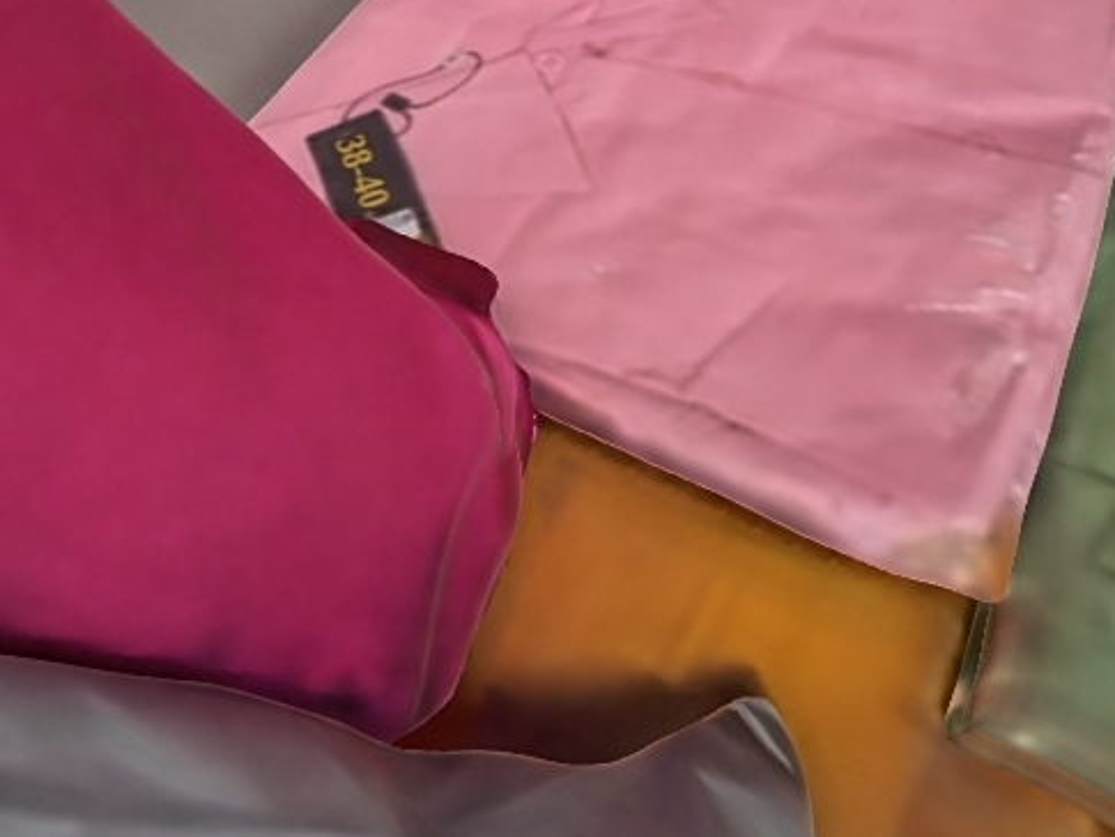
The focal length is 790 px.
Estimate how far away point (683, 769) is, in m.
0.17
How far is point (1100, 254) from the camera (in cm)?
26.2
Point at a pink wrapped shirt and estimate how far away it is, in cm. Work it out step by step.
Location: (727, 132)
Edges: (292, 77), (1086, 293)
Apparent span = √((1086 − 292)² + (293 − 77)²) = 823 px
True span ≈ 29.7 cm
Depth = focal length × true span ÷ apparent span = 790 × 29.7 ÷ 823 = 28.5 cm
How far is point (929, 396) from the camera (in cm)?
22.2
